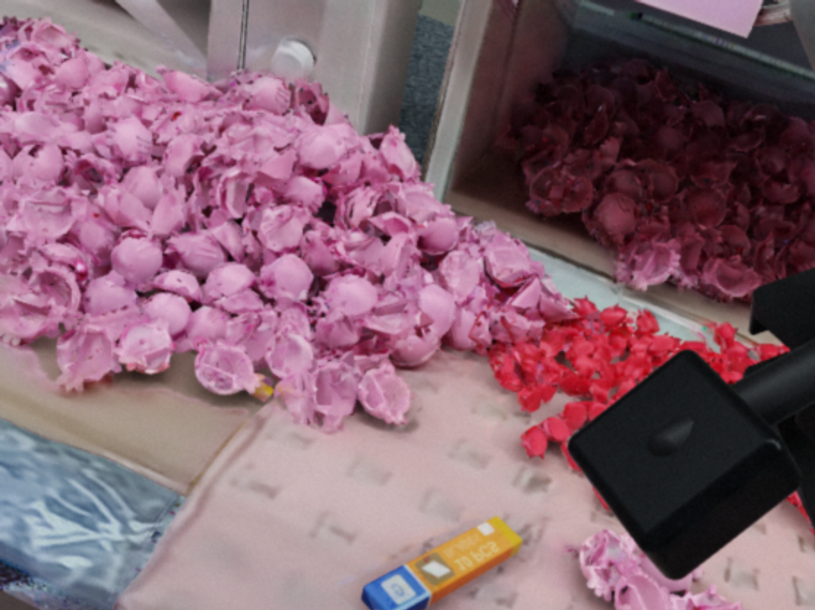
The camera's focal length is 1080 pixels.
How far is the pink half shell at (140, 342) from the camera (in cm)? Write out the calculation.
Physical span ~ 2.8 cm
Edge pixels: (120, 340), (175, 347)
Span in the image = sqrt((175 - 120)**2 + (347 - 340)**2) = 55 px
Distance from the camera = focal length * physical span / span in the image = 1080 * 2.8 / 55 = 55.0 cm
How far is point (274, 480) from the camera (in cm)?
50.8
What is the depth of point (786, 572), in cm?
53.7
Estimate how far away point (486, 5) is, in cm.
58.3
